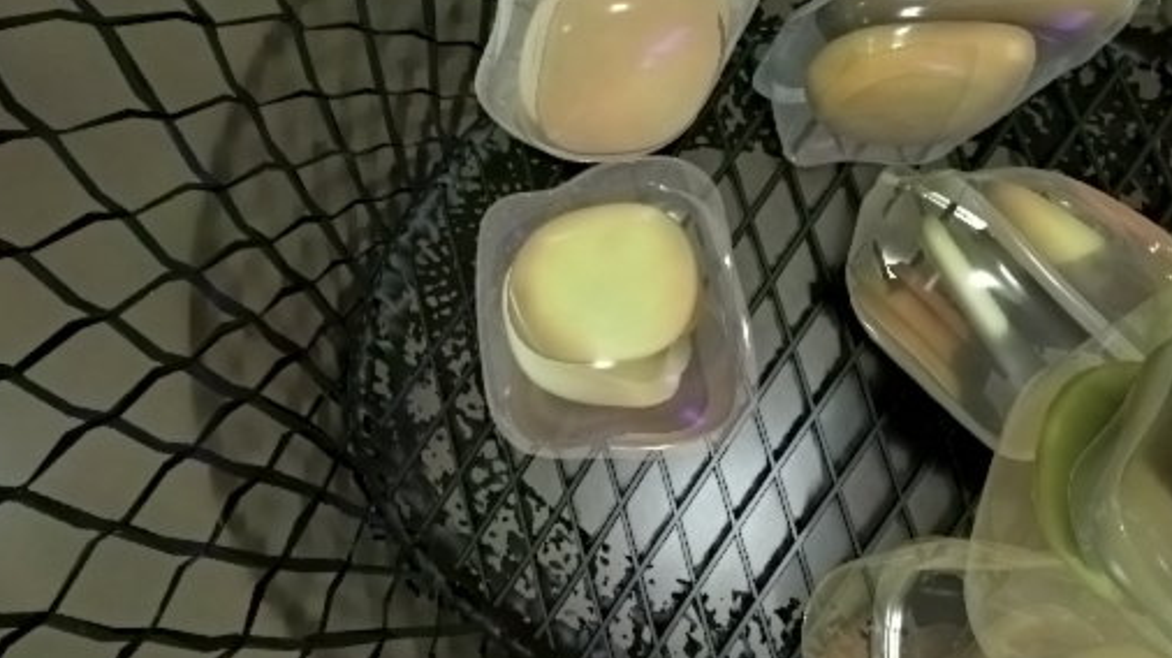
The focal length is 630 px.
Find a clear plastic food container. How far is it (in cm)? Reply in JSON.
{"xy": [619, 283], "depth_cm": 7.8}
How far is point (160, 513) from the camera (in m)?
0.120
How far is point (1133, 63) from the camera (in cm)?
9.8
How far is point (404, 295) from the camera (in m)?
0.118
